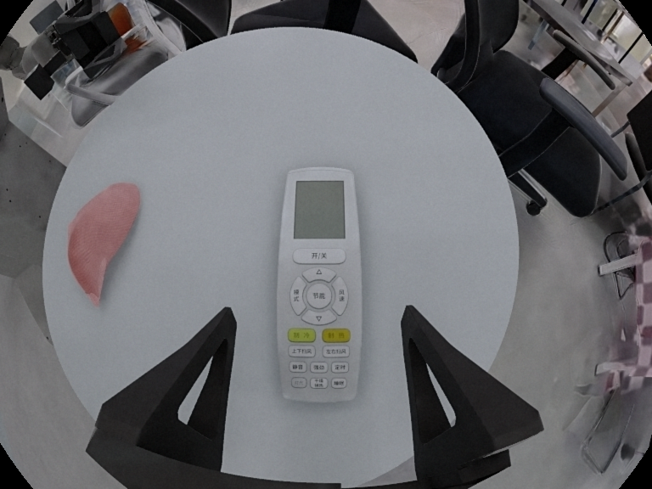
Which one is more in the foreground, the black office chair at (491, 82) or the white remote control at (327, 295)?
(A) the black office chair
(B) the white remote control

B

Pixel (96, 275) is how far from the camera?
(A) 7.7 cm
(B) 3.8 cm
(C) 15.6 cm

C

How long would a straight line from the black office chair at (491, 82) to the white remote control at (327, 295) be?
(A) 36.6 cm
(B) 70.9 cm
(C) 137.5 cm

B

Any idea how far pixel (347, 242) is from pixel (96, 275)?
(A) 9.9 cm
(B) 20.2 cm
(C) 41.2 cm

B

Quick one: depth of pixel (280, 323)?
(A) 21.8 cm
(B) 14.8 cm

B

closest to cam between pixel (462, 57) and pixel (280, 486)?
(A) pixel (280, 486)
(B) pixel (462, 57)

A

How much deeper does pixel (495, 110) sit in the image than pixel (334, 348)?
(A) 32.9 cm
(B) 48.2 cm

A

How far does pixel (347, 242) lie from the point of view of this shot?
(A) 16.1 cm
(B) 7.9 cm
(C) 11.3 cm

A

